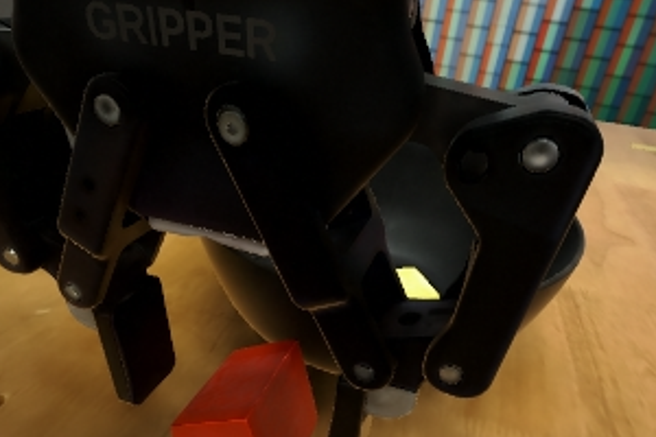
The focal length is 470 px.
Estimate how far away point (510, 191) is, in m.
0.073
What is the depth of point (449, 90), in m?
0.077
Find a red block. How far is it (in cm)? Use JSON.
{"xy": [263, 392], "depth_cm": 14.4}
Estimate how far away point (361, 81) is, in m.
0.074
